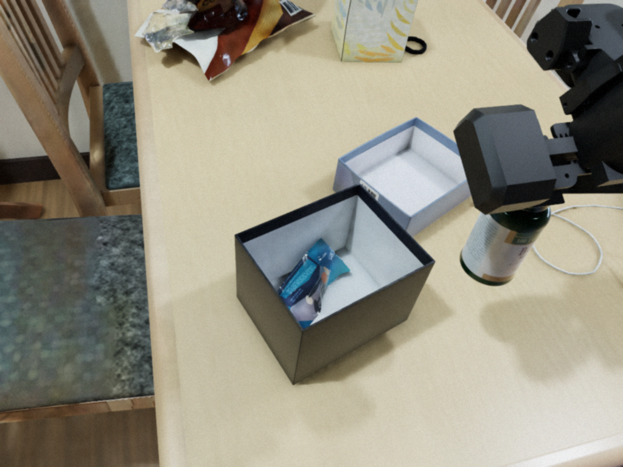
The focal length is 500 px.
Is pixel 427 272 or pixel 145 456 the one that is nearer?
pixel 427 272

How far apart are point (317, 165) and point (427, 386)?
0.338m

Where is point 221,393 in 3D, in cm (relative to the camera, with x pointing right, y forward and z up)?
(-8.7, 48.5, -15.4)

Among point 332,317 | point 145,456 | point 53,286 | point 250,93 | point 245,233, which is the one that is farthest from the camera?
point 145,456

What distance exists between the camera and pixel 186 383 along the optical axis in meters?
0.487

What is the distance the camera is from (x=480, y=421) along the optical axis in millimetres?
494

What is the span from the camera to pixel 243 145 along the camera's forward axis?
0.719 meters

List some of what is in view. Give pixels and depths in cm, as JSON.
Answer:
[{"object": "chair", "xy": [526, 14], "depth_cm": 122.0}, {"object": "snack bag", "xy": [156, 30], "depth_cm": 78.5}, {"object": "black box", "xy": [401, 279], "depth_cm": 45.8}]

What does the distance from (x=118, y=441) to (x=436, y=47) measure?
1.107 meters

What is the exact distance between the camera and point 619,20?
1.010 feet

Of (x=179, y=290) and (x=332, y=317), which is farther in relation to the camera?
(x=179, y=290)

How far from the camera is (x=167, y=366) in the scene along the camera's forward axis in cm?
49.6

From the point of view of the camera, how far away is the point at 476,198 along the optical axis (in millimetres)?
300

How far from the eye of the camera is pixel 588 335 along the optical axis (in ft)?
1.874

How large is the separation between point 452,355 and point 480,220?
18.4 centimetres

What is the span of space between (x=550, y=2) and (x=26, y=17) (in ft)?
5.060

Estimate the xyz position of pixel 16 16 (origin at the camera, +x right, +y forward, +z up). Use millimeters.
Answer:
(-561, 953, 412)

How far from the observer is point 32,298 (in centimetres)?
84.6
